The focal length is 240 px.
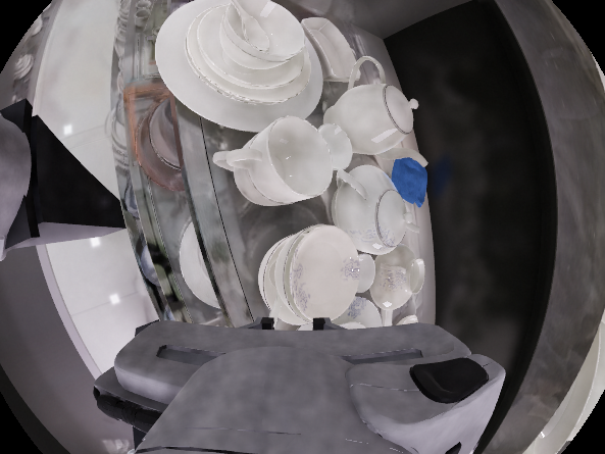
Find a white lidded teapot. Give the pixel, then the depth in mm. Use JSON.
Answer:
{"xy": [357, 188], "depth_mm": 296}

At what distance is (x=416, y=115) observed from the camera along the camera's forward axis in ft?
1.893

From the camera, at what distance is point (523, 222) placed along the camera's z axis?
40.9 cm

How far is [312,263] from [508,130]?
0.577 m

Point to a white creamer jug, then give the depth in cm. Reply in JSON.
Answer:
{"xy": [388, 286], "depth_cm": 40.4}

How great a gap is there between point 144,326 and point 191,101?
1.125 m

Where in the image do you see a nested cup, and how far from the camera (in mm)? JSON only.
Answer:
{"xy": [279, 153], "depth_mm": 280}

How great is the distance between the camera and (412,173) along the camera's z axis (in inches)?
20.49

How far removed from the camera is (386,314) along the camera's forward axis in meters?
0.479

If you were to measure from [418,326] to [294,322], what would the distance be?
0.570ft

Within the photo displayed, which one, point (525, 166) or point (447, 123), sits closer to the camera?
point (525, 166)

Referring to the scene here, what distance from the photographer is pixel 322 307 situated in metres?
0.275

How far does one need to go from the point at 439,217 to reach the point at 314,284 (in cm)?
52.9

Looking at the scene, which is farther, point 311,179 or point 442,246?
point 442,246

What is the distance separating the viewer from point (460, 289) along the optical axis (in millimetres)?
600

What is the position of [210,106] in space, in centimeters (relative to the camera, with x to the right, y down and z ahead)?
(-11.4, -15.1, 25.2)

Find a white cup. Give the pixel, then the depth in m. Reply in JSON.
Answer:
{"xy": [246, 180], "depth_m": 0.239}

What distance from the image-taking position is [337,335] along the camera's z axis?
133 mm

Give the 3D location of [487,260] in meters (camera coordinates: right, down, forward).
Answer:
(0.521, 0.091, 0.515)

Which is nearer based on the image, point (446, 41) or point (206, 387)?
point (206, 387)

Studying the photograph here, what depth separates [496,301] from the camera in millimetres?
503
